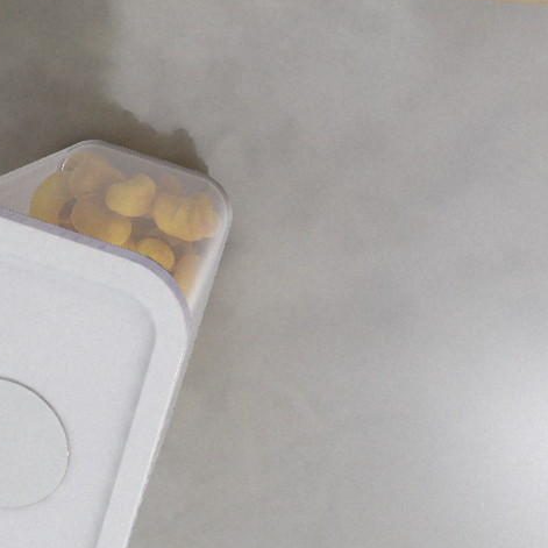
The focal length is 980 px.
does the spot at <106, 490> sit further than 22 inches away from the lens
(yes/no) No.
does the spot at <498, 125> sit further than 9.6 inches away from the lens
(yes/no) Yes.
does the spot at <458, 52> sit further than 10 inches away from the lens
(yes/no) Yes.
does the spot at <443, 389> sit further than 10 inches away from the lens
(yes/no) Yes.
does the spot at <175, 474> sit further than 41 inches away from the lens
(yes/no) No.
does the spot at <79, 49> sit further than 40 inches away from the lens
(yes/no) No.
